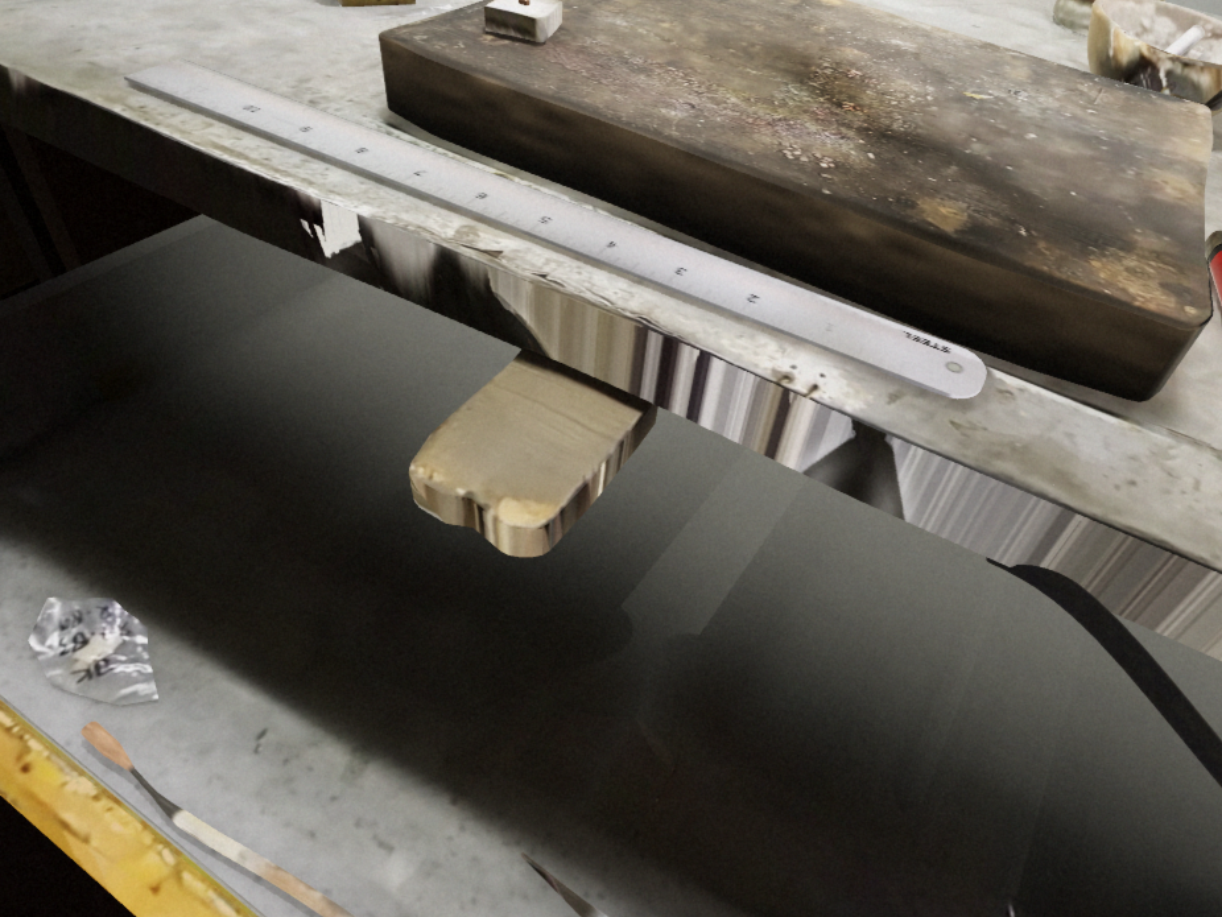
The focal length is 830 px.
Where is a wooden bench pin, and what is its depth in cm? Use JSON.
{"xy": [528, 417], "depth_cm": 24.9}
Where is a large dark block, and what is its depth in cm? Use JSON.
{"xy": [836, 193], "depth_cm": 26.0}
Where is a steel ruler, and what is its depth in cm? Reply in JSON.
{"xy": [866, 343], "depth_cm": 24.9}
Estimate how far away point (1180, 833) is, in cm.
38.6
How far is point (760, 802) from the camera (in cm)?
37.3
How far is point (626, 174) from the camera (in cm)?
28.3
